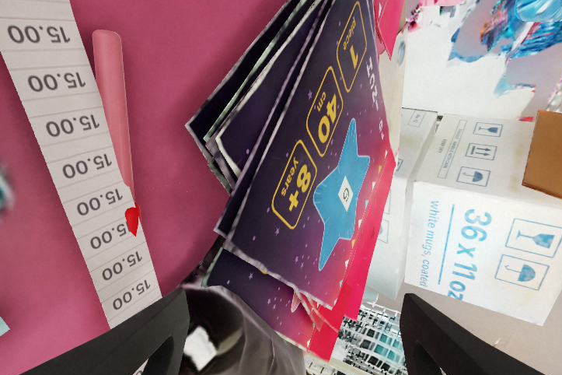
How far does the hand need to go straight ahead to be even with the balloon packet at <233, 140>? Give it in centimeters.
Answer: about 4.8 cm
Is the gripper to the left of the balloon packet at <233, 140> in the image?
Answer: nope
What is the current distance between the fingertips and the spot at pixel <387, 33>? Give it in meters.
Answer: about 0.269 m
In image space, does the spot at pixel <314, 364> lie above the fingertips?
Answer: nope
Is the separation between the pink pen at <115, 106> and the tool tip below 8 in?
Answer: yep
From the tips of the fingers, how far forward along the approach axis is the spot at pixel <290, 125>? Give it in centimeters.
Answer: about 7.6 cm
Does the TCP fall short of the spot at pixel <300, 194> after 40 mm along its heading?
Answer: yep
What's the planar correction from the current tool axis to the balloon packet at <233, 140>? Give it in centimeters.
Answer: left by 2.5 cm and up by 4.2 cm
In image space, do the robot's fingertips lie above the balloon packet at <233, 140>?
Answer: nope
